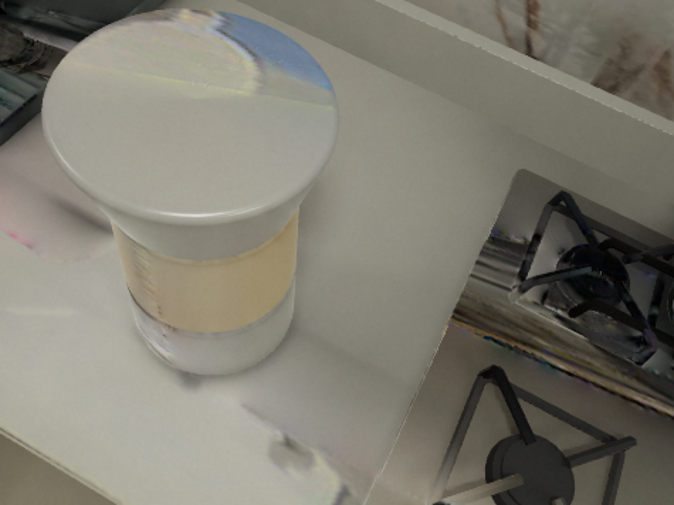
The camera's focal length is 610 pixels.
The white disc at (193, 159) and the food tub at (193, 349): which one is nearer to the camera? Comparing the white disc at (193, 159) and the food tub at (193, 349), the smaller distance from the camera belongs to the white disc.
Tell me the distance from the viewpoint to pixel (162, 341). I need it in cm. The z-distance from the camera to pixel (162, 341) is 55.4cm.
Along the viewing direction, how far away is pixel (153, 30)? I need it in cm. Looking through the camera, pixel (153, 30) is about 43.7cm away.
